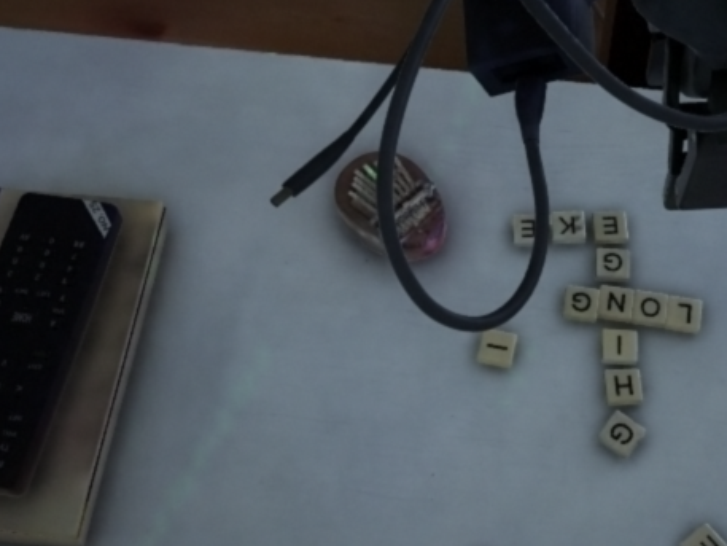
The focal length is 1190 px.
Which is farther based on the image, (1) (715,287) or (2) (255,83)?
(2) (255,83)

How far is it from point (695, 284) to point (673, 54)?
205mm

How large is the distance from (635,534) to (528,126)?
28.3 cm

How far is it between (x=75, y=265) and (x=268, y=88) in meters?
0.180

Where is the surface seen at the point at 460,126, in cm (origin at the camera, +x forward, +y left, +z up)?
(72.4, -5.9, 8.9)

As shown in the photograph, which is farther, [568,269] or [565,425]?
[568,269]

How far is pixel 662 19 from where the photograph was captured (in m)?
0.455

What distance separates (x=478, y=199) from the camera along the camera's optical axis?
0.699 metres

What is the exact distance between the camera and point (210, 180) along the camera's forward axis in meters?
0.723

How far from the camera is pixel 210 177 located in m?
0.724

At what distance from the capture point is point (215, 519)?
62.8cm

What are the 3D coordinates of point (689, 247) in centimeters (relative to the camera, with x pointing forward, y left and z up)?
(67.1, -18.7, 1.4)

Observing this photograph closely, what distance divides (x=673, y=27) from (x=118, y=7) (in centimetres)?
125.6

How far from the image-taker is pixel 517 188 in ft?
2.297

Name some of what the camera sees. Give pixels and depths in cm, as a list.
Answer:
- black remote control (38, 284): 63.9 cm

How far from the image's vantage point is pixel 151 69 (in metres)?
0.766

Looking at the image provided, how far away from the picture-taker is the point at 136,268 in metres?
0.666

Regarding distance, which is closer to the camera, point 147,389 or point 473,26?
point 473,26
